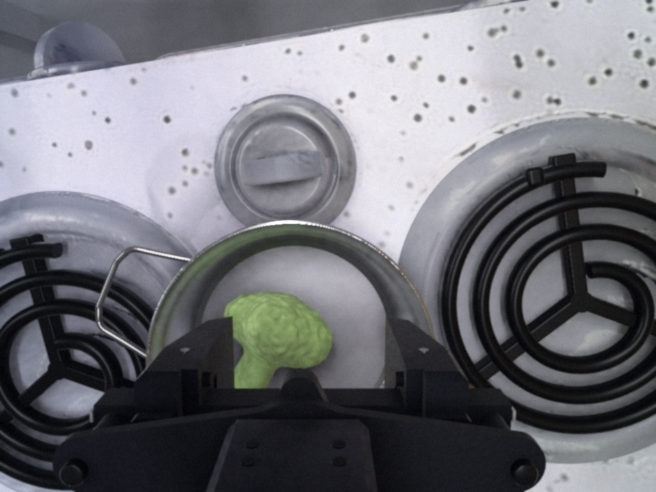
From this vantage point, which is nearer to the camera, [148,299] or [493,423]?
[493,423]

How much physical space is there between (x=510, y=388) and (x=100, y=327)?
0.158 metres

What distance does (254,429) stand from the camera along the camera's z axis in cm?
11.4

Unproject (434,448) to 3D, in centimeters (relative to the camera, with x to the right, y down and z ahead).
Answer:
(2.2, 4.2, 12.1)

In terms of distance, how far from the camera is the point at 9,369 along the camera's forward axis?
238mm

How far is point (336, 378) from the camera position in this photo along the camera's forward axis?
0.766ft

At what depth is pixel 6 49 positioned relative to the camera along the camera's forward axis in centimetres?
76.6

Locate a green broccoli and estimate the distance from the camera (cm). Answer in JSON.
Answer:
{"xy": [271, 344], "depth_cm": 19.2}

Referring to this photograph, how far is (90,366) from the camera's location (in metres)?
0.239

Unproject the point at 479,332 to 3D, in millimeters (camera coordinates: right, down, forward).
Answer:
(57, 32, 217)

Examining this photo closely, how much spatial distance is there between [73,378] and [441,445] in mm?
169

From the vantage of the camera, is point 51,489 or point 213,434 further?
point 51,489

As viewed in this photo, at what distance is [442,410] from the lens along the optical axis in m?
0.133

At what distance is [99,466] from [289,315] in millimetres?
85

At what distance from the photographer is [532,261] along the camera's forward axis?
21.1 cm

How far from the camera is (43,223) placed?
0.750 ft

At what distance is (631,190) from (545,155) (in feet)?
0.121

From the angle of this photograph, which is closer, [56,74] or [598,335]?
[598,335]
